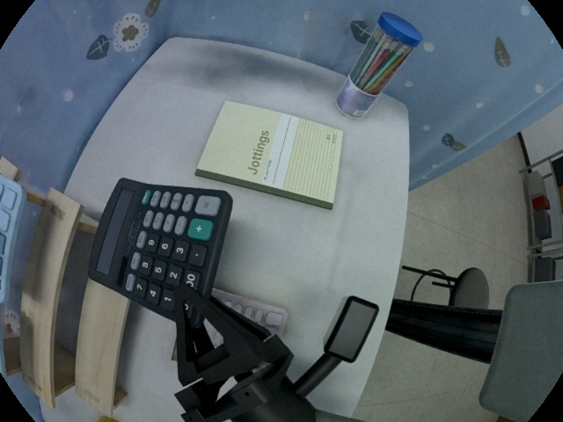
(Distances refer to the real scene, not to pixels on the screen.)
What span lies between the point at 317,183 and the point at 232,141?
14.5 cm

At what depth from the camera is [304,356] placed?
0.904 feet

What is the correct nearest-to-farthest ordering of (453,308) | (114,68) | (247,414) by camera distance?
(247,414)
(114,68)
(453,308)

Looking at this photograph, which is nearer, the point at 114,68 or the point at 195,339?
the point at 195,339

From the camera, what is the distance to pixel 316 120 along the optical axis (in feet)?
1.22

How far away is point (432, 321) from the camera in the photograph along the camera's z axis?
0.39 metres

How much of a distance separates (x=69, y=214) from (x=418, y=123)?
0.73 meters

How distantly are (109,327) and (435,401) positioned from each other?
196.5cm

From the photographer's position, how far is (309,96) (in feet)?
1.26

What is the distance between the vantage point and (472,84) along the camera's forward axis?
0.998 feet

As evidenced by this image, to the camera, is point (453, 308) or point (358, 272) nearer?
point (358, 272)

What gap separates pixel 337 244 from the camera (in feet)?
1.06

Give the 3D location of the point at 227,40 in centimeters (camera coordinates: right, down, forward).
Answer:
(-12.8, -40.6, 41.2)

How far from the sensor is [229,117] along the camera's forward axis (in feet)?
1.11

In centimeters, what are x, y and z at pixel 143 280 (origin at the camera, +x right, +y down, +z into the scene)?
(-12.3, 6.2, 16.7)

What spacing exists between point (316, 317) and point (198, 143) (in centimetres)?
32.0

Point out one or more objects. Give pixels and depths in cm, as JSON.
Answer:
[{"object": "clear pencil tube", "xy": [361, 78], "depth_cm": 29.5}, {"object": "black calculator", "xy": [135, 223], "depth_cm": 19.4}, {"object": "light wooden tiered shelf", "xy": [99, 340], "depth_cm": 18.8}, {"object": "pale yellow-green notebook", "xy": [237, 141], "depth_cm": 33.2}]

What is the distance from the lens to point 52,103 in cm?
19.3
